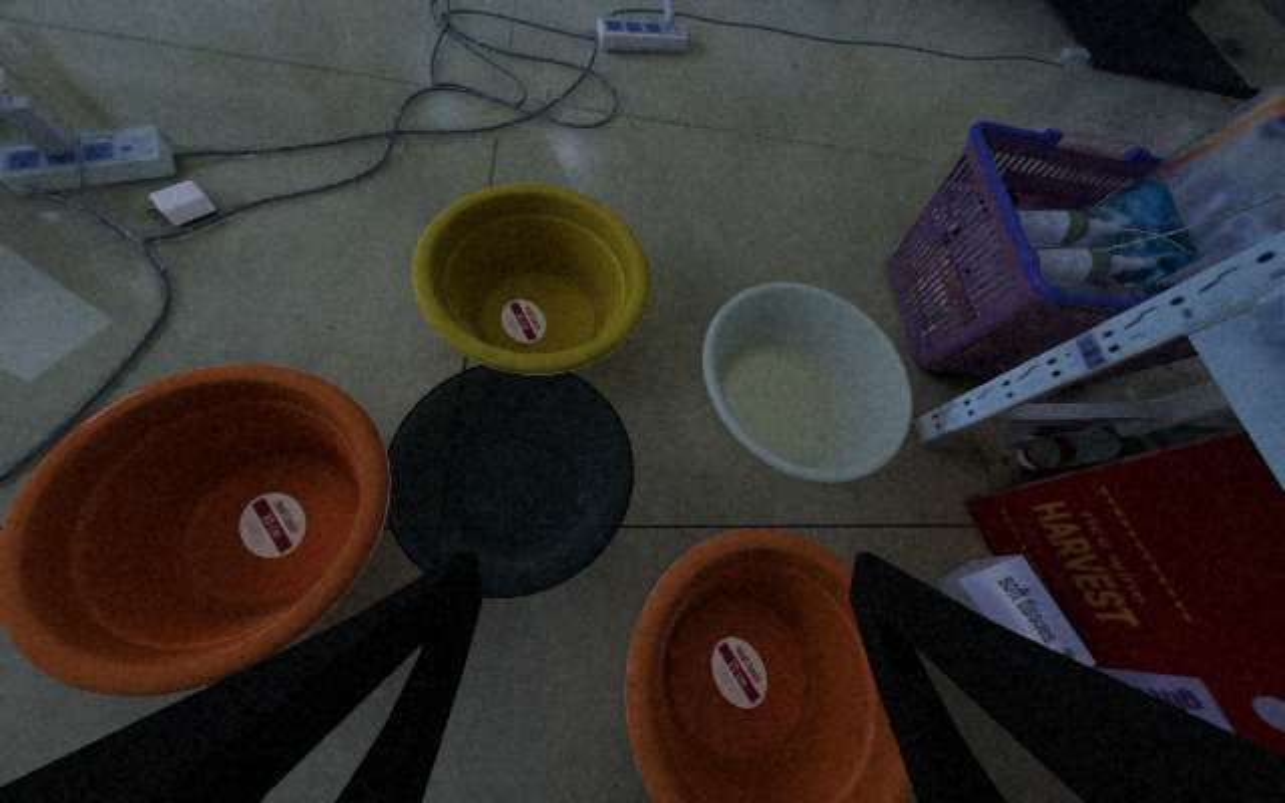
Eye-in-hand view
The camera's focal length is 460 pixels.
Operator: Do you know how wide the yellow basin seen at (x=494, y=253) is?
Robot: 29.5 cm
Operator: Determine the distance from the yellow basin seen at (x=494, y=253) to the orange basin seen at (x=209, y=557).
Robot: 49.7 cm
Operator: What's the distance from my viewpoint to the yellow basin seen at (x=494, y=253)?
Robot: 68.0 cm
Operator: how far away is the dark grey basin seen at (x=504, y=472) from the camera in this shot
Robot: 59.2 cm
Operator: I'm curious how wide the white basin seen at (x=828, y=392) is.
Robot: 29.0 cm
